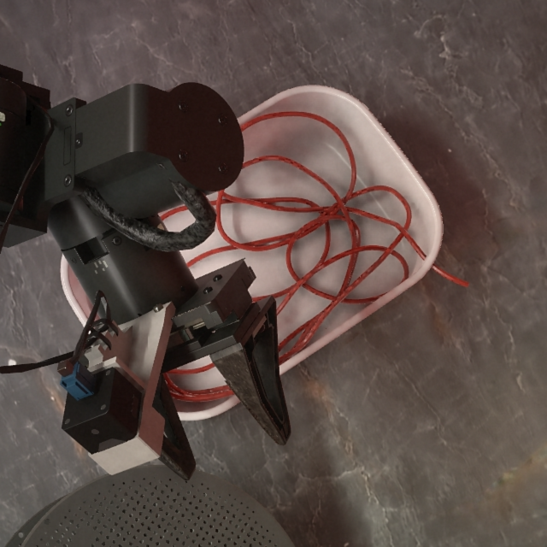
The image puts the spot at pixel (140, 78) at a depth of 39.5 in.
The spot at pixel (95, 132) appears at a camera distance of 26.4 in.
The 3D distance between the spot at pixel (261, 197) and the red cable @ (308, 227) comes to 1.7 in.
The red cable @ (308, 227) is at a depth of 37.7 in.
